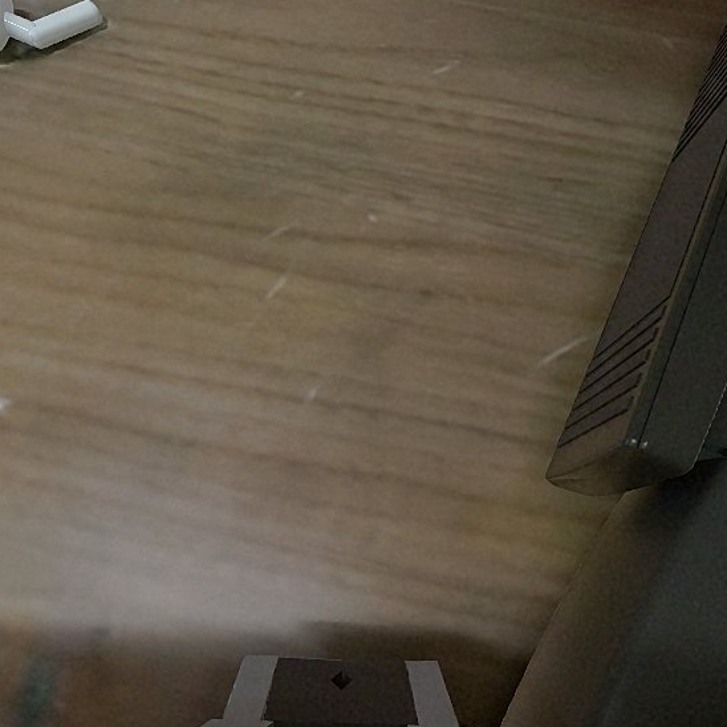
Question: Tell me the distance between the camera and the spot at pixel (x=256, y=386). Use mm.
Answer: Roughly 117 millimetres from the viewpoint.

Question: What's the distance from my viewpoint to the spot at pixel (x=94, y=214), in mm?
Answer: 131 millimetres.

Question: Camera distance of the spot at pixel (x=492, y=92), in mm?
Answer: Roughly 150 millimetres.

Question: Find the depth of the spot at pixel (x=275, y=394). Use mm.
Answer: I'd estimate 117 millimetres.

Question: Say the depth of the spot at pixel (x=650, y=166). Use mm.
Answer: I'd estimate 143 millimetres.

Question: What's the 3D distance the spot at pixel (x=406, y=70) to the spot at pixel (x=492, y=92), in mm?
Answer: 25 millimetres

Question: How far is the spot at pixel (x=406, y=70) from where the picture was taken, in mm?
Answer: It's about 151 millimetres away.

